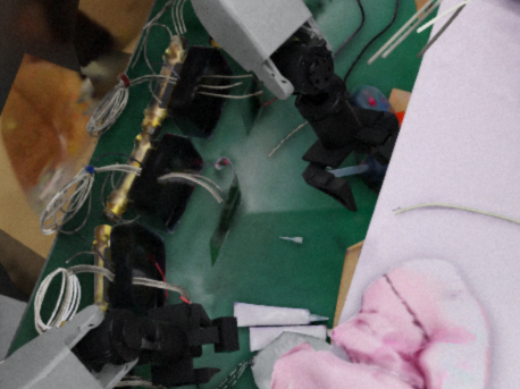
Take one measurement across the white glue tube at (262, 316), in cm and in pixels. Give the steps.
Actual size ≈ 11.2 cm
Endpoints: (233, 313), (309, 321)
Size in pixels = √((309 - 233)² + (321 - 313)²) = 76 px
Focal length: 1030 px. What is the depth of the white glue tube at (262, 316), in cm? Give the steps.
Depth = focal length × actual size / size in pixels = 1030 × 11.2 / 76 = 151.8 cm
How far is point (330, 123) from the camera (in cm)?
133.2
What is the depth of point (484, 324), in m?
0.996
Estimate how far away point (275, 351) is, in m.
1.488
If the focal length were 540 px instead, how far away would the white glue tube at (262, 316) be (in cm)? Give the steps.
Depth = focal length × actual size / size in pixels = 540 × 11.2 / 76 = 79.6 cm
